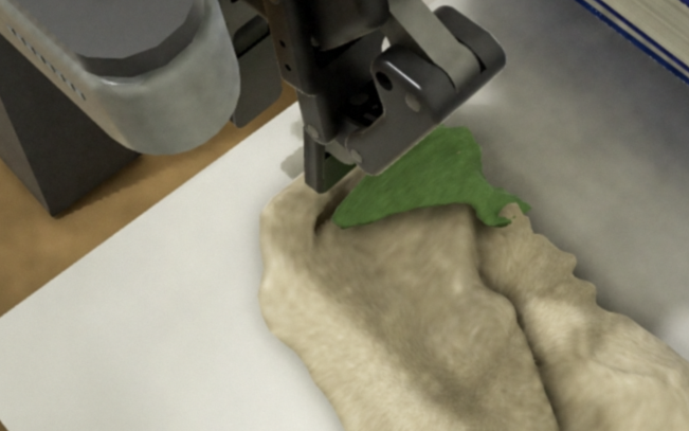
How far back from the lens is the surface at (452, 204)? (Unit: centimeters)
37.1
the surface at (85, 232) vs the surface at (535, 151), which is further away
surface at (85, 232)
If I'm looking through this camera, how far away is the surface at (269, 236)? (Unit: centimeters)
38.7
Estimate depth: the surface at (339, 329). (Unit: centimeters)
36.1
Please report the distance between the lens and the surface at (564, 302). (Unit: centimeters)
36.4
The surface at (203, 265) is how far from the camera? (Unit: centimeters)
38.8
